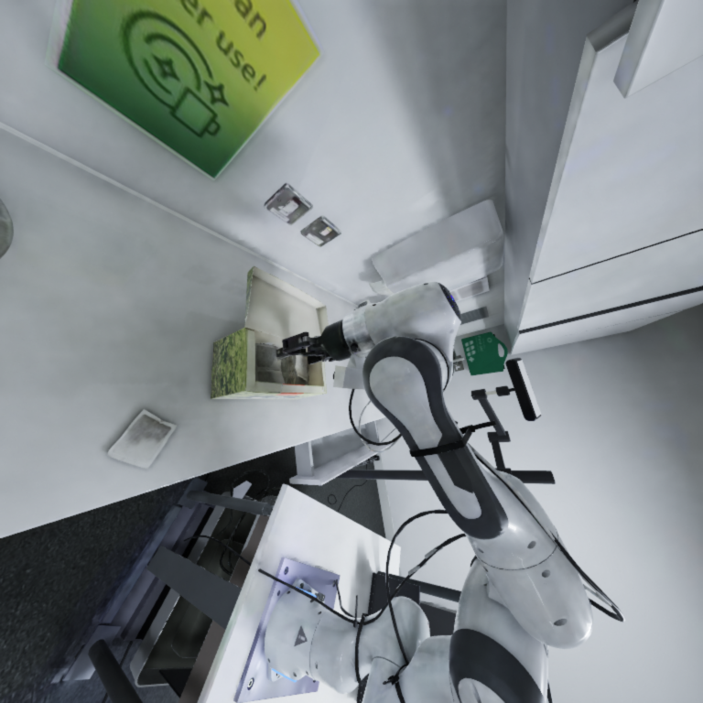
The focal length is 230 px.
How far away does the tea bag seen at 151,433 sit from the point where this was shot (cm)? Use a full sentence. Answer: The distance from the camera to the tea bag seen at 151,433 comes out to 40.4 centimeters.
I want to know how far pixel 682,141 is from the camera. [cm] Use a full sentence. Answer: The camera sees pixel 682,141 at a depth of 23.3 centimeters.
Please tell me the depth of the green tea box seen at 275,297 as seen from the camera. [cm] Use a full sentence. Answer: The estimated depth of the green tea box seen at 275,297 from the camera is 56.8 centimeters.
